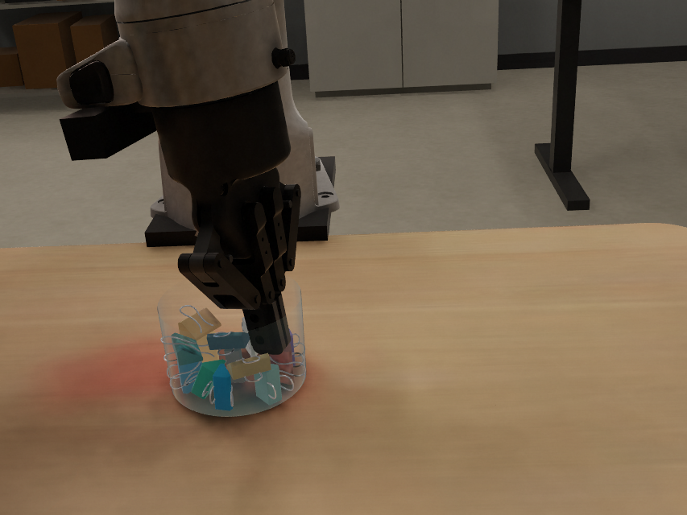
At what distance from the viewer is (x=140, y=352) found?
0.621 meters

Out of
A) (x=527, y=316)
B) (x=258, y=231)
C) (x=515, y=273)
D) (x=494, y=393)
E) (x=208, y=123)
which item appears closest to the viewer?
(x=208, y=123)

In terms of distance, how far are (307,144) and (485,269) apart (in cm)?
20.7

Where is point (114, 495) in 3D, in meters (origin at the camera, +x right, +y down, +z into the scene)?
(-0.129, 0.135, 0.480)

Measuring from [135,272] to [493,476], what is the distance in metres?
0.394

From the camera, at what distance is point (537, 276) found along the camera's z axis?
27.56 inches

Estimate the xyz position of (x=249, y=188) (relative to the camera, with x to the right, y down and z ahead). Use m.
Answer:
(-0.056, -0.041, 0.509)

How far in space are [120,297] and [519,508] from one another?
1.274 ft

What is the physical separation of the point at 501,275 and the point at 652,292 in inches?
4.63

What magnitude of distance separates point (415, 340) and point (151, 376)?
0.620 ft

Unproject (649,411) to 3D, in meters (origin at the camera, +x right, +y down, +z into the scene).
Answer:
(0.188, 0.095, 0.526)

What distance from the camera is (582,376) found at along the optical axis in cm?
56.5

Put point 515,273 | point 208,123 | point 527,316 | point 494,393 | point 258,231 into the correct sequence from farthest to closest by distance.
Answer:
point 515,273
point 527,316
point 494,393
point 258,231
point 208,123

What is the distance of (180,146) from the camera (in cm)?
47.4

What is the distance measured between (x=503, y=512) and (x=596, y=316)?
229 millimetres

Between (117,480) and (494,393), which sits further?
(494,393)

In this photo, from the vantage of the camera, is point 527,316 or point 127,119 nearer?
point 127,119

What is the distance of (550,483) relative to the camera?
471 millimetres

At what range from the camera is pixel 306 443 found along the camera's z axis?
0.514 meters

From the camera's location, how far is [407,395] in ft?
1.820

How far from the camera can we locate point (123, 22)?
0.457m

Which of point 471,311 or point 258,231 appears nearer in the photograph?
point 258,231

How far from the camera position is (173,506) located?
46.9 centimetres
